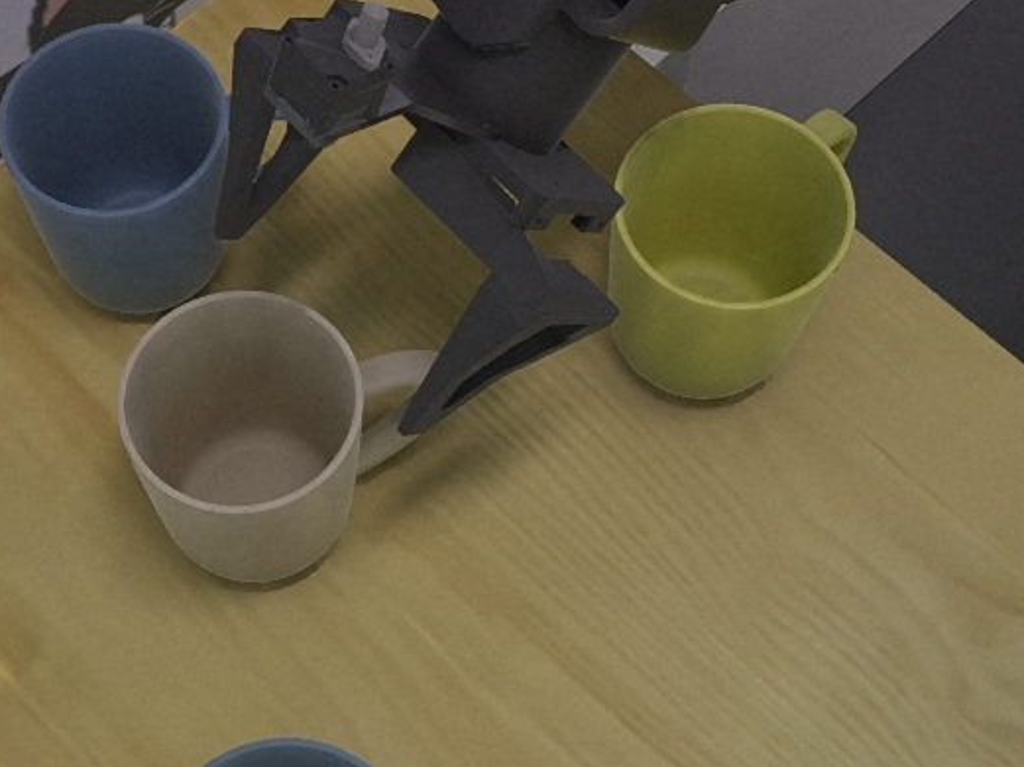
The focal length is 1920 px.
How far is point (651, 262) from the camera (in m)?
0.80
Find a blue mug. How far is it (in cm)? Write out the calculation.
Location: (101, 177)
Endpoints: (113, 23), (113, 310)
Size in the image = 310 - 23 = 287 px
True size ~ 11.5 cm
Depth = focal length * true size / size in the image = 1920 * 11.5 / 287 = 76.9 cm
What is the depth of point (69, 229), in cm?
73.0
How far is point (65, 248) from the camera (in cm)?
75.2
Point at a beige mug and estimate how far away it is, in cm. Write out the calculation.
Location: (256, 471)
Endpoints: (208, 569), (306, 305)
Size in the image = sqrt((306 - 208)**2 + (569 - 305)**2) = 282 px
True size ~ 10.9 cm
Depth = focal length * true size / size in the image = 1920 * 10.9 / 282 = 74.2 cm
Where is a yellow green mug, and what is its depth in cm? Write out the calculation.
Location: (684, 227)
Endpoints: (725, 394), (737, 104)
Size in the image = sqrt((737 - 725)**2 + (394 - 104)**2) = 290 px
True size ~ 11.4 cm
Depth = focal length * true size / size in the image = 1920 * 11.4 / 290 = 75.5 cm
